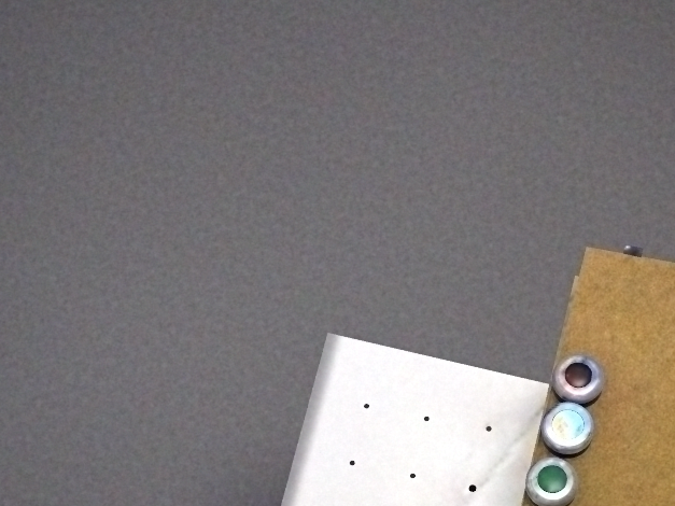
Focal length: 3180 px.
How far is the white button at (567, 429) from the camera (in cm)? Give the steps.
Physical size ≈ 7.7 cm
Opposite edges: (567, 402), (567, 458)
Size in the image = 458 - 402 = 56 px
Distance = focal length · physical size / size in the image = 3180 · 7.7 / 56 = 437.2 cm
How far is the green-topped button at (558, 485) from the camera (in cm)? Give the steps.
Physical size ≈ 7.2 cm
Opposite edges: (525, 485), (578, 485)
Size in the image = 578 - 525 = 53 px
Distance = focal length · physical size / size in the image = 3180 · 7.2 / 53 = 432.0 cm
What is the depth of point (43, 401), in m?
5.794
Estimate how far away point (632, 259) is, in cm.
456.2
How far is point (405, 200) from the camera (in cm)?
597.2
